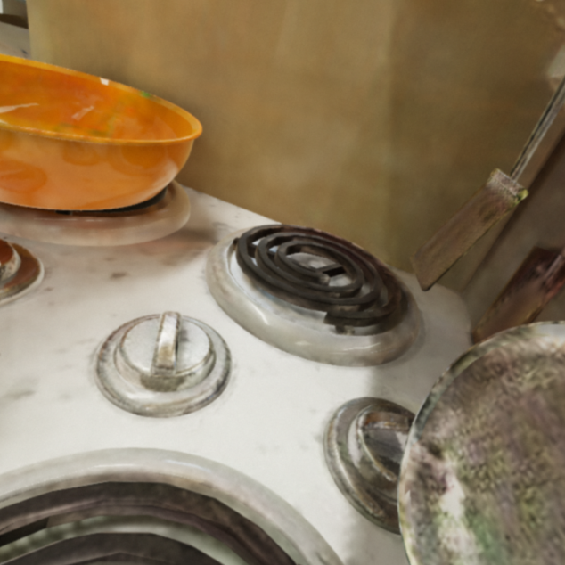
From the viewpoint of this photo, the hanging spatula @ (504, 195) is 111 mm away.
The distance from the camera to the hob knob @ (143, 359) comes out to 131 mm.
The orange container @ (124, 148) sits 171 mm from the camera.
The point at (449, 446) sits 60 mm from the camera.
Of the two, the point at (233, 153) and the point at (159, 373), the farther is the point at (233, 153).
From the point at (301, 241) to the hob knob @ (143, 359) it is 135 mm.
The depth at the point at (149, 200) is 232 mm.
The point at (301, 241) sits 238 mm from the camera.
